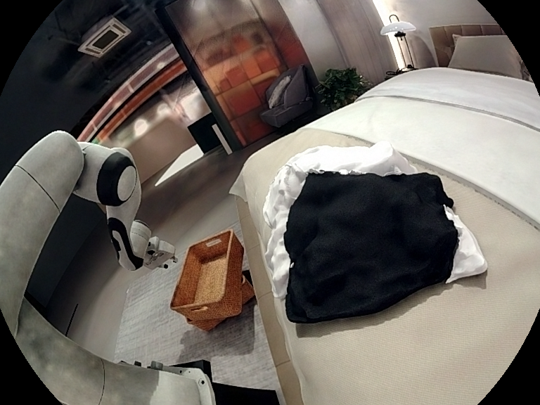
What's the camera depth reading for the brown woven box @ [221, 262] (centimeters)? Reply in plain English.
It's about 97.1 centimeters away.
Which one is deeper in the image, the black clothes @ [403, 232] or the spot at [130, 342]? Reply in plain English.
The spot at [130, 342] is deeper.
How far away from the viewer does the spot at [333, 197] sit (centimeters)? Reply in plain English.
Around 31.3 centimeters.
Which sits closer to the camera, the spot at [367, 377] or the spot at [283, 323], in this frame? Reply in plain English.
the spot at [367, 377]
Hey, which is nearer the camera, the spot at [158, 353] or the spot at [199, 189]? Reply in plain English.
It looks like the spot at [158, 353] is nearer.
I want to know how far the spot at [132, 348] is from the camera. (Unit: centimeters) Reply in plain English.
82.6 centimeters, roughly.
